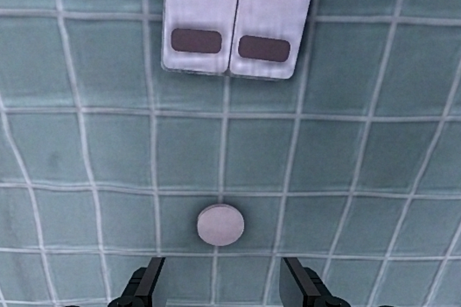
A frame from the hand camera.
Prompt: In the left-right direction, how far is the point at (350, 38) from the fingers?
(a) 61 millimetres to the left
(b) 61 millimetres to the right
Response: (b) 61 millimetres to the right

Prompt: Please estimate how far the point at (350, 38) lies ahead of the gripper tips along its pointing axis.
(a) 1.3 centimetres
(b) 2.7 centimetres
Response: (b) 2.7 centimetres

